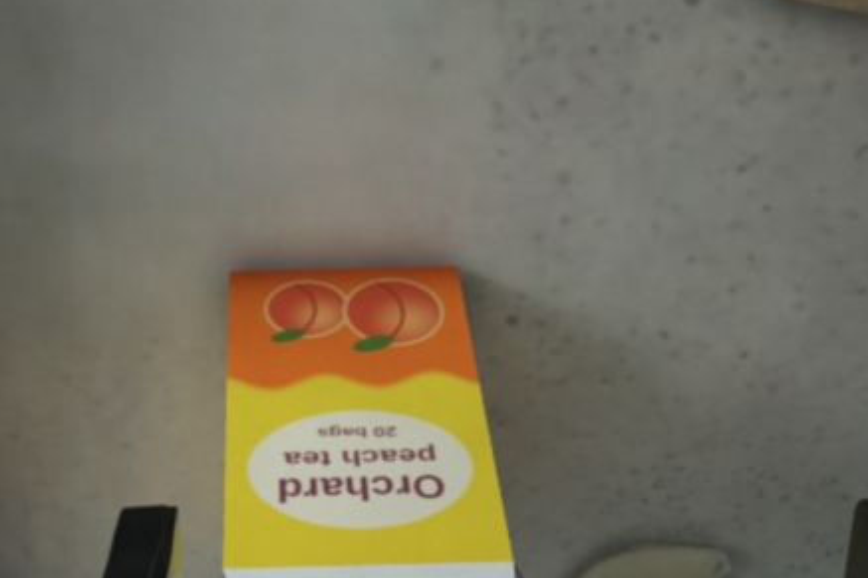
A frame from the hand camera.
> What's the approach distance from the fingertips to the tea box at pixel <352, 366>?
15.3 centimeters
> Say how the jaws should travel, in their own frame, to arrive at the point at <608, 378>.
7.8 centimeters to the right; 5.1 centimeters down; 21.1 centimeters forward
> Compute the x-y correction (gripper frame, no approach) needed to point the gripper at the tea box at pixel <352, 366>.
0.8 centimeters to the left; 2.8 centimeters down
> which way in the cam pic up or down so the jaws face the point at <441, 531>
down
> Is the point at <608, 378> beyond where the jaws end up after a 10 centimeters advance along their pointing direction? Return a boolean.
true
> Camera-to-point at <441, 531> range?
28.2 centimeters
